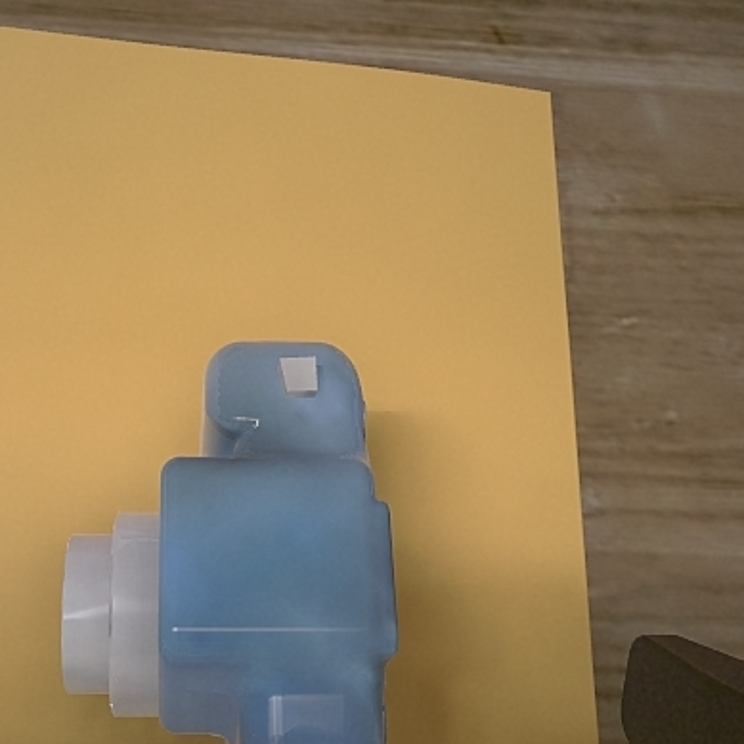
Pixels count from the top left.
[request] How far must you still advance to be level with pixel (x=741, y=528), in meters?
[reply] about 0.106 meters
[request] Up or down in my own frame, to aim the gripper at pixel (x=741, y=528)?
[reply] down
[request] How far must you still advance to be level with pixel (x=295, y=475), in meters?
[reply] about 0.049 meters
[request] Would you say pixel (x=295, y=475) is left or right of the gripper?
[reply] right
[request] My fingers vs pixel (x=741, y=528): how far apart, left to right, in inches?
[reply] right by 4.5 inches
